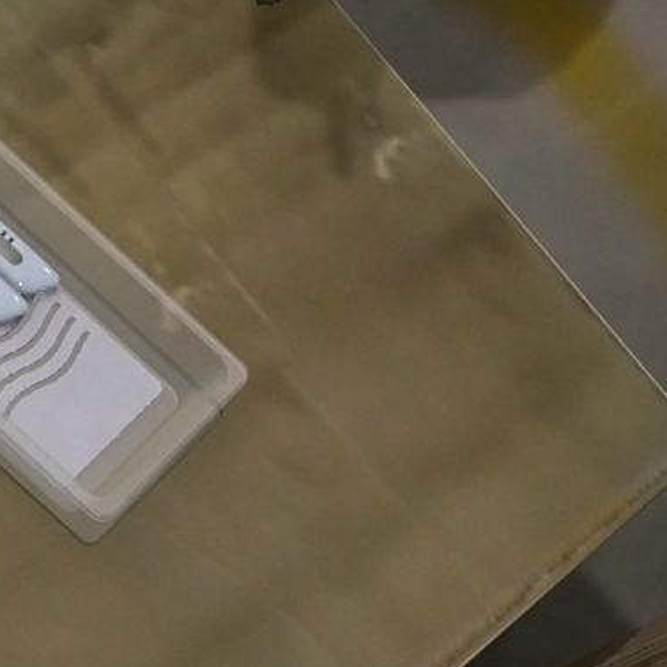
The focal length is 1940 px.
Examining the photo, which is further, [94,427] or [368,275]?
[368,275]

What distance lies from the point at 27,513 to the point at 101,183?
207mm

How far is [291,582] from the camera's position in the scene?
1103 millimetres

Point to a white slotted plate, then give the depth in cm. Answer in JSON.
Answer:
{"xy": [101, 370], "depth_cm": 111.0}

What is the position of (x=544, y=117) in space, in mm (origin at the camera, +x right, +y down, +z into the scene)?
(232, -238, 2154)

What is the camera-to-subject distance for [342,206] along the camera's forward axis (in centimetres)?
119.4

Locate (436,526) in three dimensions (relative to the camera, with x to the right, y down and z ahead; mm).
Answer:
(60, 113, 1137)

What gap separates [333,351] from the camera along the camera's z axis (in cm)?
115.9

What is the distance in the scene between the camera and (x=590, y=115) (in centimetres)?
217.0

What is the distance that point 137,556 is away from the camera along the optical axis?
1087 millimetres

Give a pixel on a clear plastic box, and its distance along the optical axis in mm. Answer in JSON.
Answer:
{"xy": [133, 310], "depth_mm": 1095}

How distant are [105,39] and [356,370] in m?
0.251

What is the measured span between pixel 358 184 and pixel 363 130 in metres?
0.038

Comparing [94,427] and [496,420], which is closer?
[94,427]

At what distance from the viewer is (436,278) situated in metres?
1.193

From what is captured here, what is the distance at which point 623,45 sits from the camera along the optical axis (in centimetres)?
221.3

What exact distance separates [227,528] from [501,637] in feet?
2.884

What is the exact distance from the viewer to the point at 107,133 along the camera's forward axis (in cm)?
117.2
